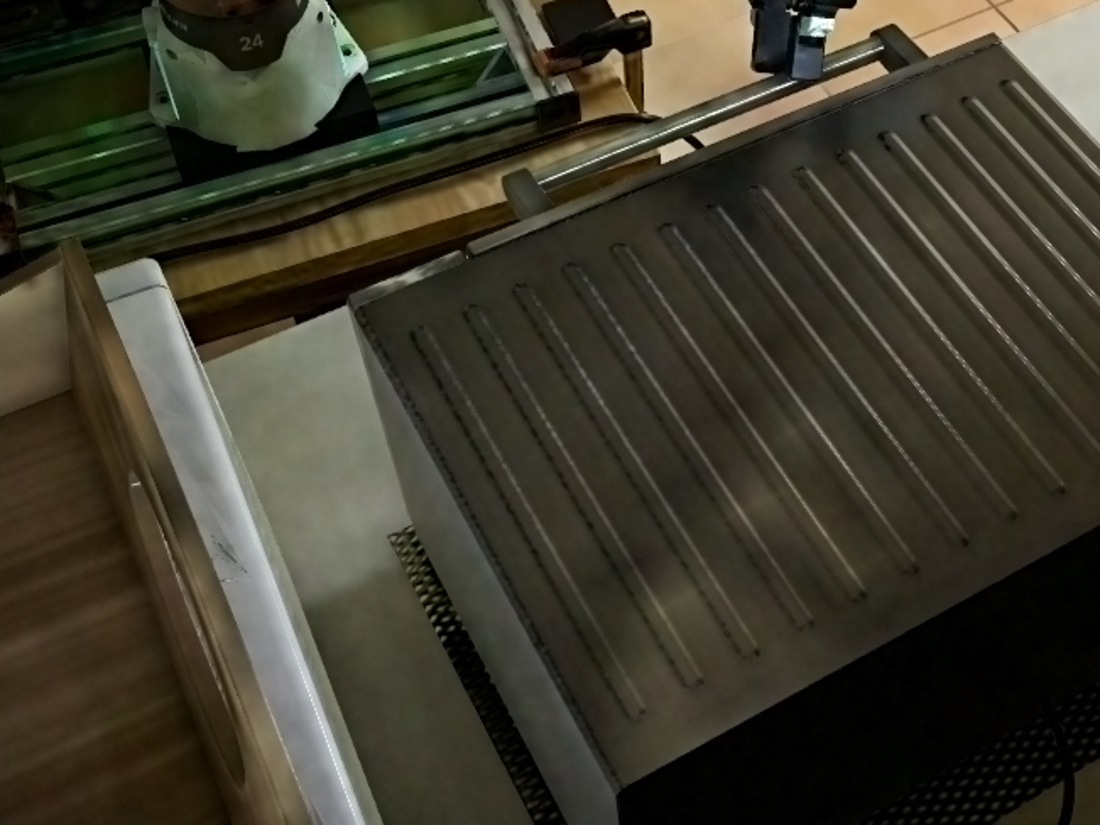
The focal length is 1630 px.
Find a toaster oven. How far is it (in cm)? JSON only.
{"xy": [1067, 437], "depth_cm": 80.8}
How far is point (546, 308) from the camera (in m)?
0.848
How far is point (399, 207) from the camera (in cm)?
143.1
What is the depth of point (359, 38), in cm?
155.6
